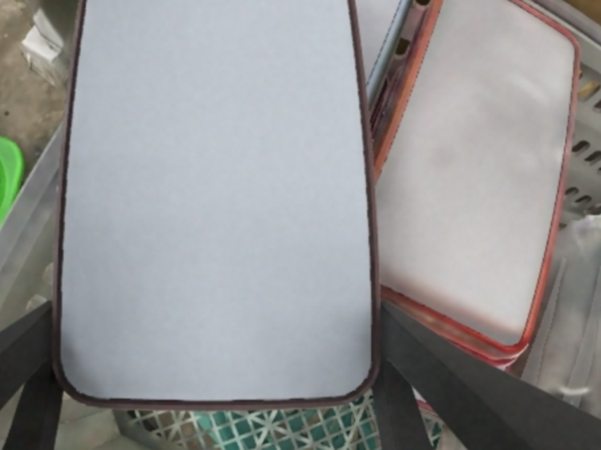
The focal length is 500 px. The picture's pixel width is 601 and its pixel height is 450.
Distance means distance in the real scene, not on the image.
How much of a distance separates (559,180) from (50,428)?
19.3 centimetres

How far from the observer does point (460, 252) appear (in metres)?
0.165

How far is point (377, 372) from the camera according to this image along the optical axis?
108 millimetres

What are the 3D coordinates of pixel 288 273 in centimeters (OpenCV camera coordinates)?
(-0.3, 1.1, 10.9)

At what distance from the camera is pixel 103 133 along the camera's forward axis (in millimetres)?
107

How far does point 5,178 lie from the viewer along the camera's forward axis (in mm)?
926

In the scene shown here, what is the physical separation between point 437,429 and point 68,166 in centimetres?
38.2

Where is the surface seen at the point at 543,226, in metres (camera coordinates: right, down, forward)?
(0.092, 0.000, 0.175)

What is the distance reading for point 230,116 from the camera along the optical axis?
0.113 meters

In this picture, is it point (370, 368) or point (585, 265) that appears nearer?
point (370, 368)

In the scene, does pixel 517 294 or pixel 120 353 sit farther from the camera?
pixel 517 294

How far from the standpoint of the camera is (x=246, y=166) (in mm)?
112

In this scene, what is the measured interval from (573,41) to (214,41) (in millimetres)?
187

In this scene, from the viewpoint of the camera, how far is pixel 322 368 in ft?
0.350

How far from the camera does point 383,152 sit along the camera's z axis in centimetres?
16.9

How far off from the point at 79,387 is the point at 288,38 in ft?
0.316

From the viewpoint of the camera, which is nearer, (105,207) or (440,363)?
(440,363)
